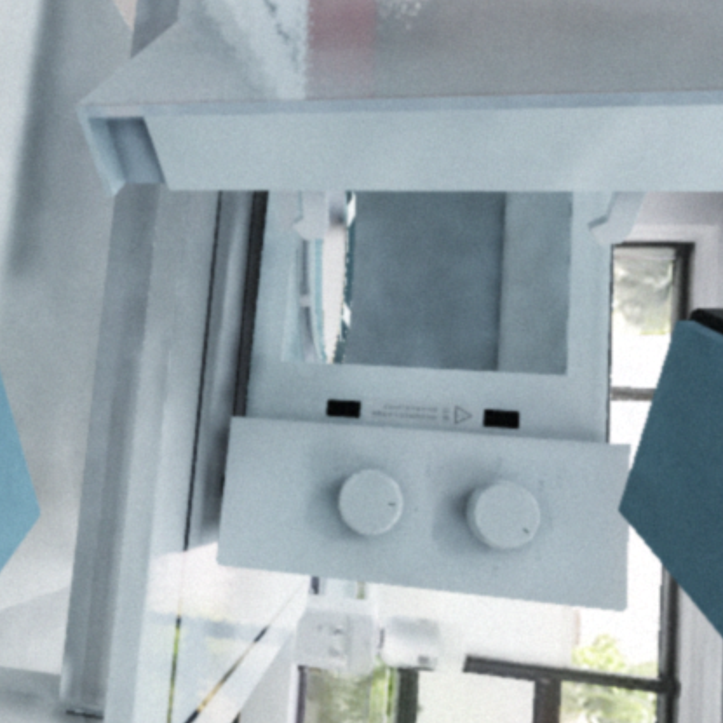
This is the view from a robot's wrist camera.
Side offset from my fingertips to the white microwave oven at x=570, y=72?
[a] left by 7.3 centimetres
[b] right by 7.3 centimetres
[b] right by 7.3 centimetres
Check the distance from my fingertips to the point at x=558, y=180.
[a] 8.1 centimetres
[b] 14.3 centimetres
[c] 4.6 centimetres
[b] 14.3 centimetres
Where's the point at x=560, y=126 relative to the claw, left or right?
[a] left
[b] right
[b] right
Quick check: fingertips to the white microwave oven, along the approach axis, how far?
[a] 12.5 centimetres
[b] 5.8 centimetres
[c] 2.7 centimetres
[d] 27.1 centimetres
[a] 12.5 centimetres
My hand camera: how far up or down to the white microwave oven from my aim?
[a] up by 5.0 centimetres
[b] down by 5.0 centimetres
[a] up by 5.0 centimetres
